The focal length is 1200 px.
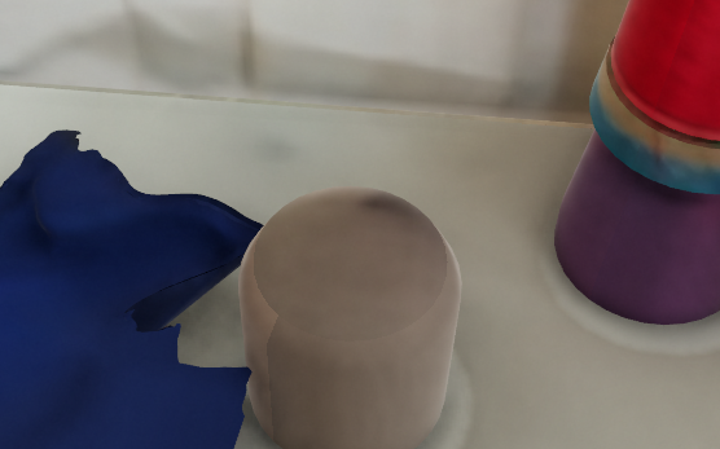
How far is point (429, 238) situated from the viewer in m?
0.350

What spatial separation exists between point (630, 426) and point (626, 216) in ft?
0.224

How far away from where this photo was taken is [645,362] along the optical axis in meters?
0.412

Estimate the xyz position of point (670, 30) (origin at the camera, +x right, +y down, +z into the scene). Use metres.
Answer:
(0.084, -0.053, 0.338)

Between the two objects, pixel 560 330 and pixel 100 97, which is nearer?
pixel 560 330

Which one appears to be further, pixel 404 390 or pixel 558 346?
pixel 558 346

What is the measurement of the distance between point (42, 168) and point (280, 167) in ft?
0.338

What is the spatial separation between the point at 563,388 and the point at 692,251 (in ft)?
0.199

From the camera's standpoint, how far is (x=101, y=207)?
37.5 cm

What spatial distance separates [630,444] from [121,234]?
17.7 centimetres

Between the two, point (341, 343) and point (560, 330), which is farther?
point (560, 330)

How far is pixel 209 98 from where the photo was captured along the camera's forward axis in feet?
1.592

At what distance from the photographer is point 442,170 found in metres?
0.463

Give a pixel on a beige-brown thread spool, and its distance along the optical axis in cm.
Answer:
[324,399], 34.5 cm

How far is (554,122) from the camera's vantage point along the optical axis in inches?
18.92

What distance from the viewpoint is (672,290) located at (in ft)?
1.333

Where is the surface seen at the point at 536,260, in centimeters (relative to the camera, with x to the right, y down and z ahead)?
(6.3, 1.3, 43.8)

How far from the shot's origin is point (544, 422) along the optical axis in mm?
396
